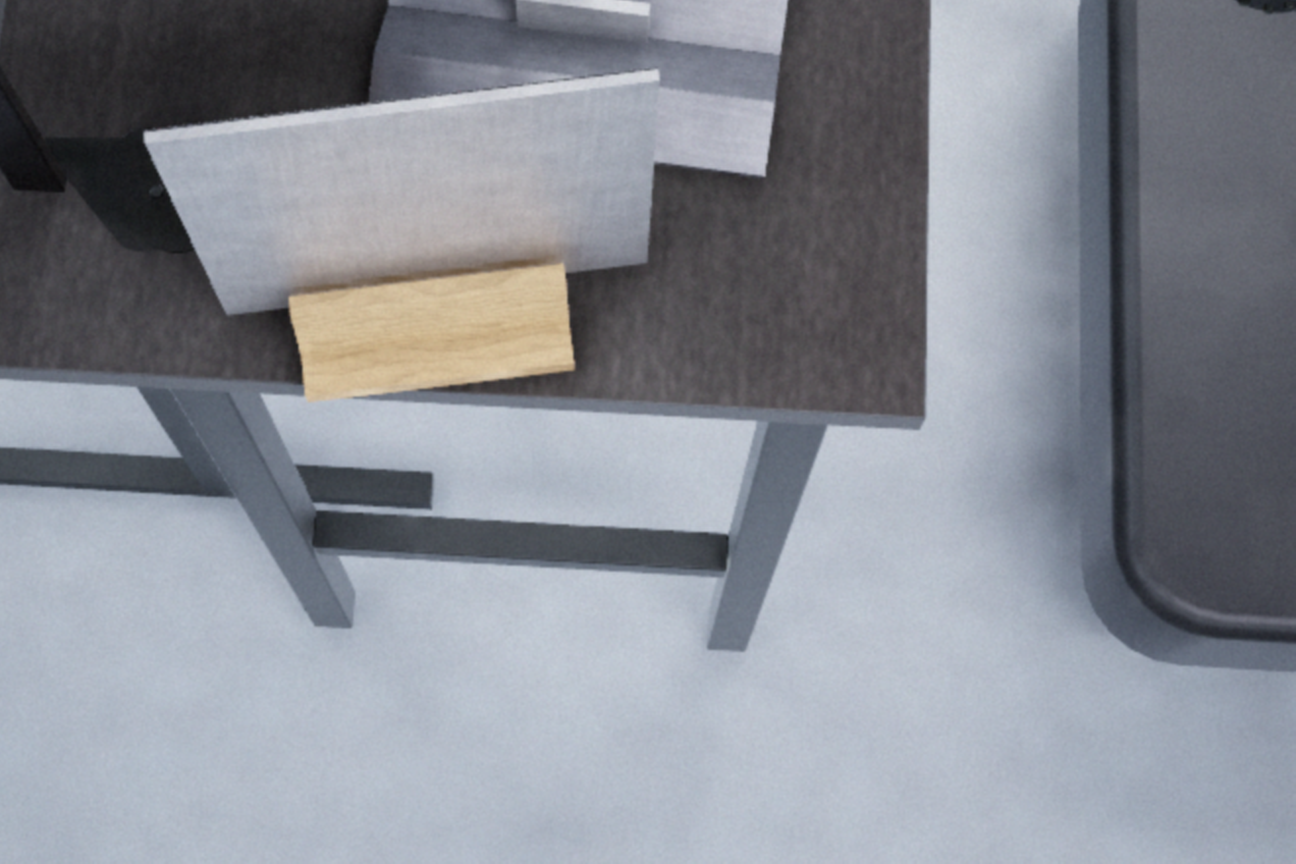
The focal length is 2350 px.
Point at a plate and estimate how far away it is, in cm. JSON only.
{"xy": [486, 205], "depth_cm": 88.2}
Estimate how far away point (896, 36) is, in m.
1.009
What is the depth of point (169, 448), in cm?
184.3
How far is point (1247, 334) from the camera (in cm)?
163.6
